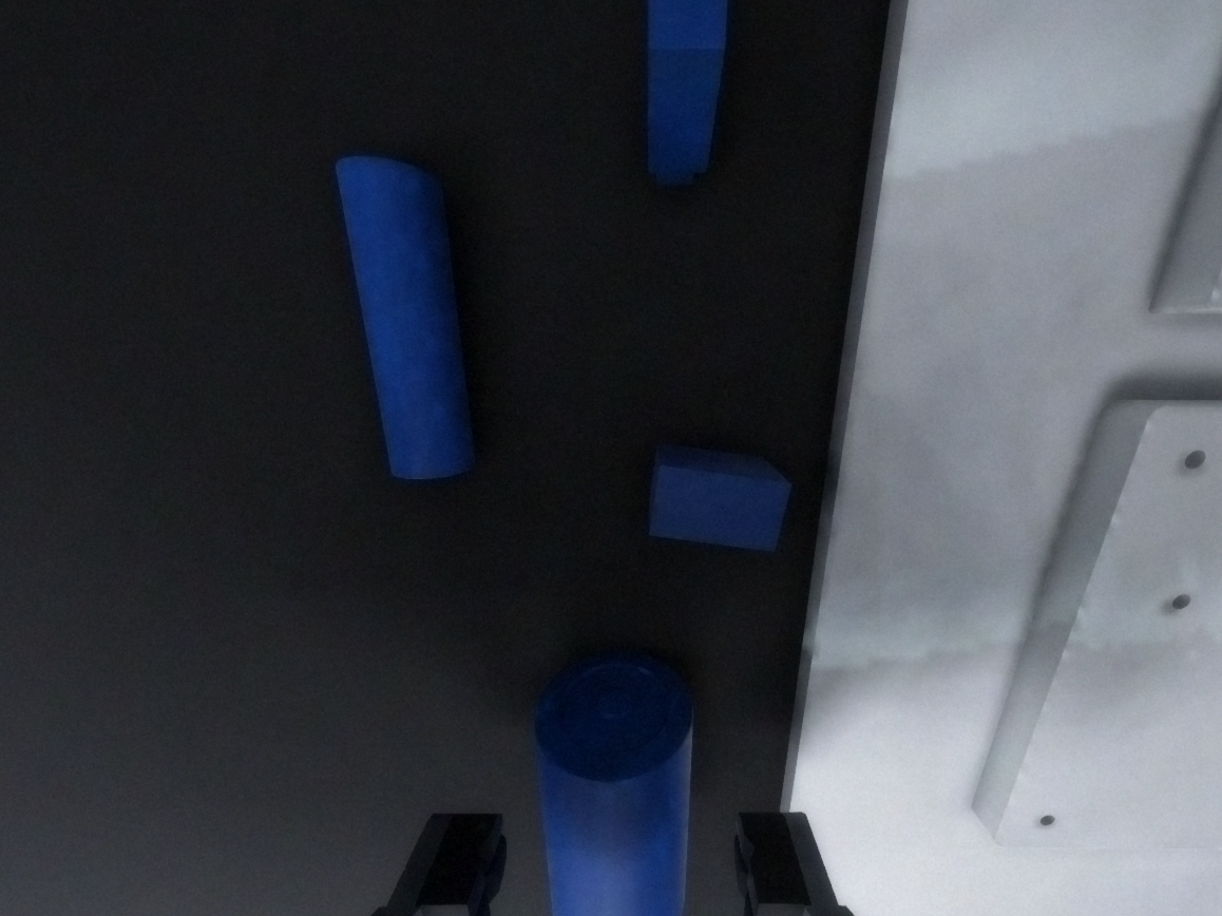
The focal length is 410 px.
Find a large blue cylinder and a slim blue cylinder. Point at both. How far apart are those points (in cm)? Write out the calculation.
Large blue cylinder: at (625, 909), depth ≈ 8.0 cm
Slim blue cylinder: at (407, 388), depth ≈ 6.9 cm
Gap in the image plane ≈ 10.6 cm
Depth gap = 8.0 - 6.9 = 1.1 cm
Total distance = √(gap in the image plane² + depth gap²) = √(10.6² + 1.1²) = 10.7 cm
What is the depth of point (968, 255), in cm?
7.0
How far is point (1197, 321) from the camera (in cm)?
7.3
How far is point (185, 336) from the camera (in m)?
0.081
